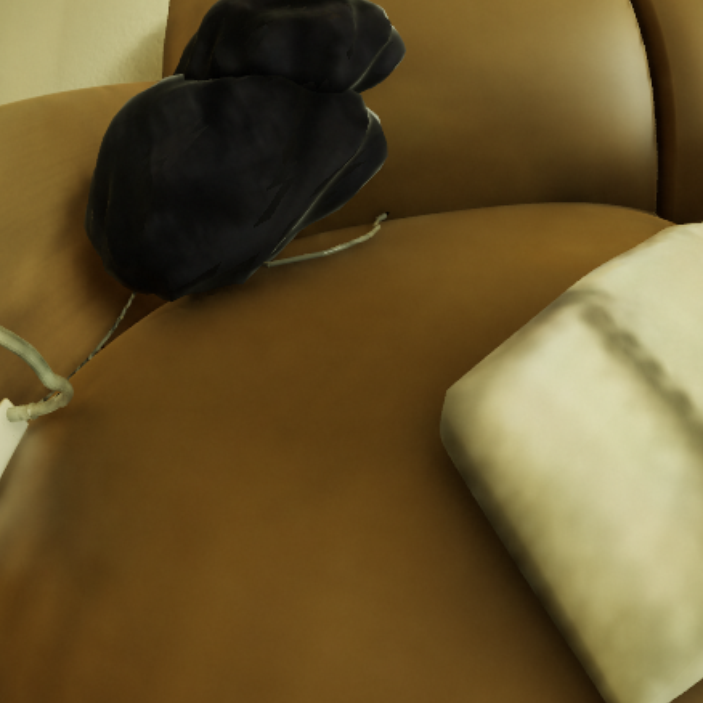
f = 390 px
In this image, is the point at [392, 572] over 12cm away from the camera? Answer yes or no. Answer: no
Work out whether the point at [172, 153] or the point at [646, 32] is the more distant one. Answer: the point at [646, 32]
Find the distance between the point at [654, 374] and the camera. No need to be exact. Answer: 6cm
